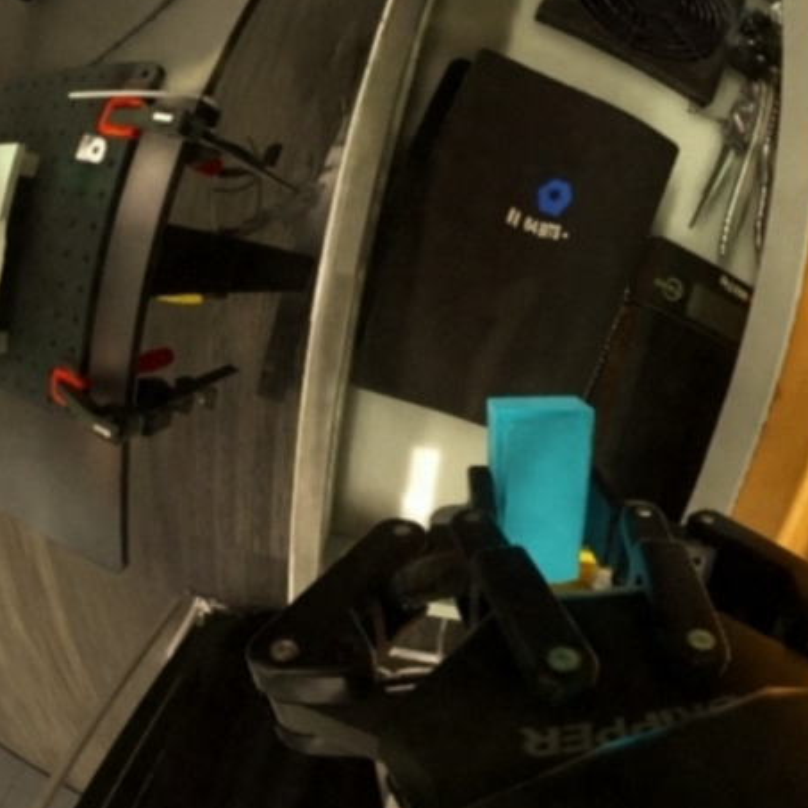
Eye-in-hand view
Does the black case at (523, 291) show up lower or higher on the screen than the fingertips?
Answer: Higher
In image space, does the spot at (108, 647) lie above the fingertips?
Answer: No
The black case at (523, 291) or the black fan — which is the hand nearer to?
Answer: The black case
